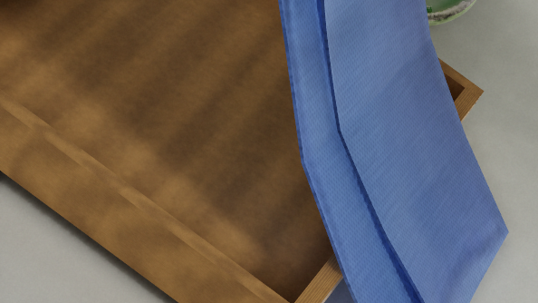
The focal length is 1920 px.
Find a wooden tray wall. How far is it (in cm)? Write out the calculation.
Pixel: (133, 236)
Endpoints: (108, 250), (147, 197)
Span in the image = √((147 − 108)² + (250 − 197)²) = 66 px
Actual span ≈ 2.6 cm
Depth = focal length × actual span / span in the image = 1920 × 2.6 / 66 = 75.6 cm
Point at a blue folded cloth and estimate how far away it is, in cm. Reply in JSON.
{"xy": [351, 109], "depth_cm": 76.9}
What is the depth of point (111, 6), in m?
0.83
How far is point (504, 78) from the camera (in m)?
0.98
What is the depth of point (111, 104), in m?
0.78
